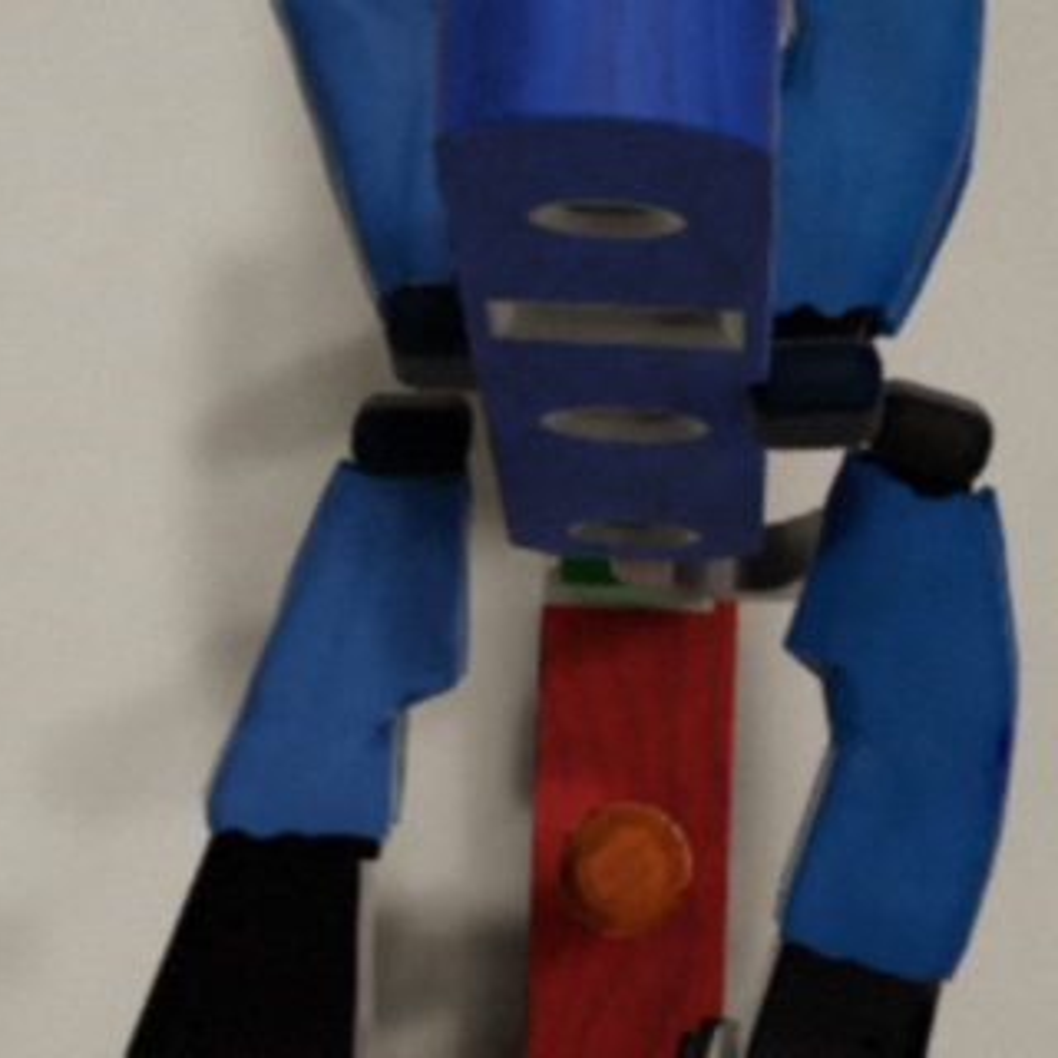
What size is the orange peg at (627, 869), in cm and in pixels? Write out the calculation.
Physical size: about 1.5 cm
Edge pixels: (555, 869), (691, 869)
Size in the image = 691 - 555 = 136 px
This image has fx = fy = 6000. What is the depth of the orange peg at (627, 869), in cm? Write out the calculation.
Distance from the camera = focal length * physical size / size in the image = 6000 * 1.5 / 136 = 66.2 cm
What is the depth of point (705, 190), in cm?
42.5
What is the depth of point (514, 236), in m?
0.443
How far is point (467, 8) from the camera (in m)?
0.413
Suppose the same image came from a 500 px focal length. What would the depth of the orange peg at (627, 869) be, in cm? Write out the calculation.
Distance from the camera = focal length * physical size / size in the image = 500 * 1.5 / 136 = 5.5 cm
